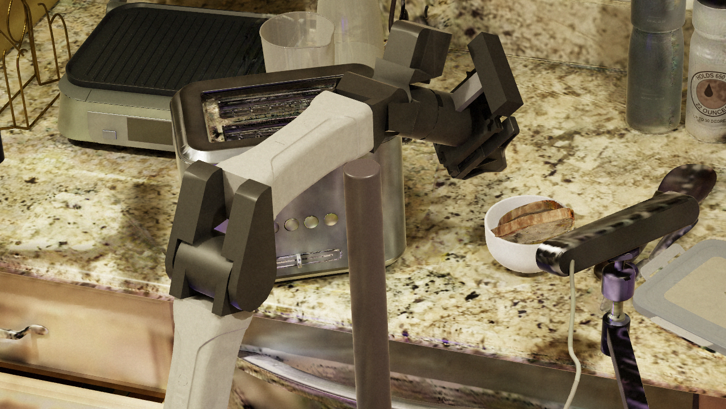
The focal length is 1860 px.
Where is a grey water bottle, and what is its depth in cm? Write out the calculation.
Position in the image: (651, 81)
Edge pixels: (627, 65), (683, 67)
Size in pixels = sqrt((683 - 627)**2 + (67 - 65)**2) = 56 px
Actual size ~ 7.2 cm
Depth = focal length * actual size / size in pixels = 1860 * 7.2 / 56 = 239.1 cm
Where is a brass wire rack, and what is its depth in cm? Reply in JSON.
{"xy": [31, 39], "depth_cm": 261.1}
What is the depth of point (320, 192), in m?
2.153
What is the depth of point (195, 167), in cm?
178.1
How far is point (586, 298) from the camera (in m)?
2.181
